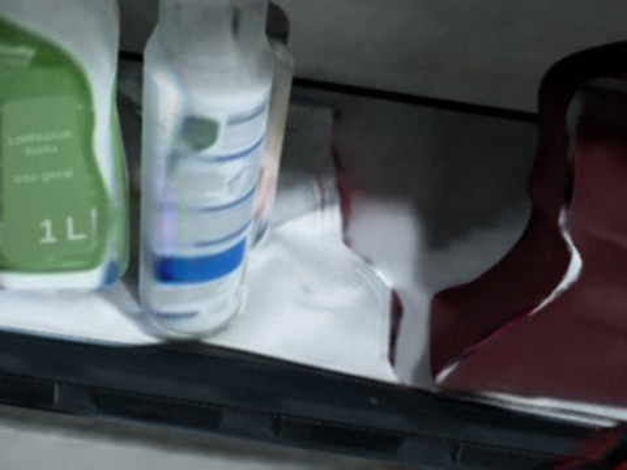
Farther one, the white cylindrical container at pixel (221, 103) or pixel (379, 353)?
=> Pixel (379, 353)
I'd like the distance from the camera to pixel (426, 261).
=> 69.4 cm
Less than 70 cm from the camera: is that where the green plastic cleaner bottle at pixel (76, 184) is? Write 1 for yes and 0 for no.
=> 1
